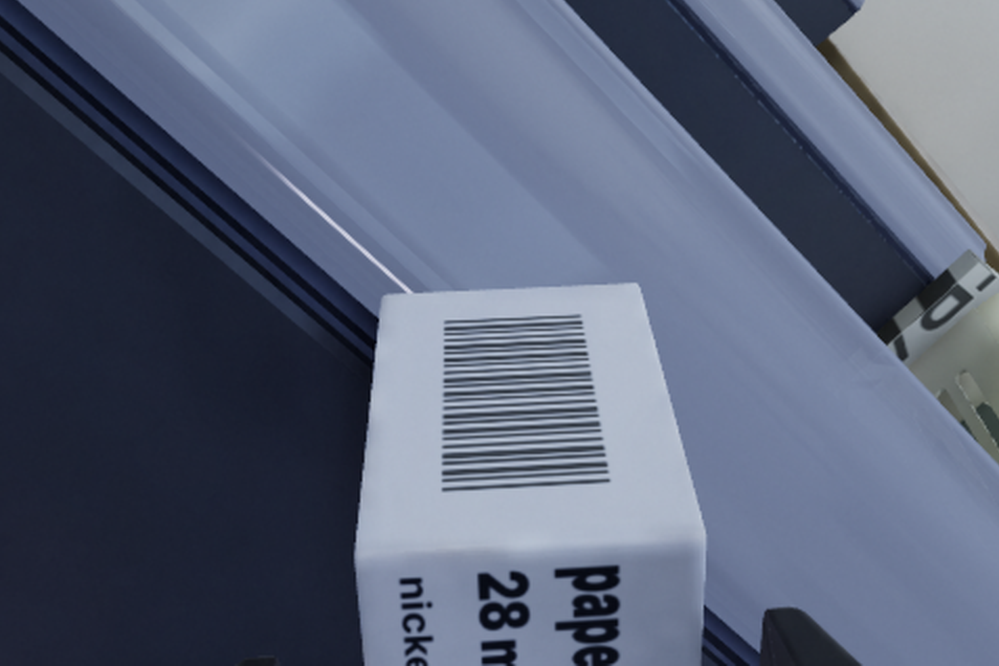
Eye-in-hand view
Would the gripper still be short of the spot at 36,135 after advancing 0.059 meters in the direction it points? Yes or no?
no
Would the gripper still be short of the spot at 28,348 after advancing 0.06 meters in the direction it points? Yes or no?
no
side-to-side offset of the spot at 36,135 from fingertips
Measured sideways from the fingers, the position of the spot at 36,135 is 4.2 centimeters left.
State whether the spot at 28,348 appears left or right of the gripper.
To center on the spot at 28,348, the arm must translate left.
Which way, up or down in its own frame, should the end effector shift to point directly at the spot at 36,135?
In the tool frame, pointing straight at the spot at 36,135 requires the gripper to move up.
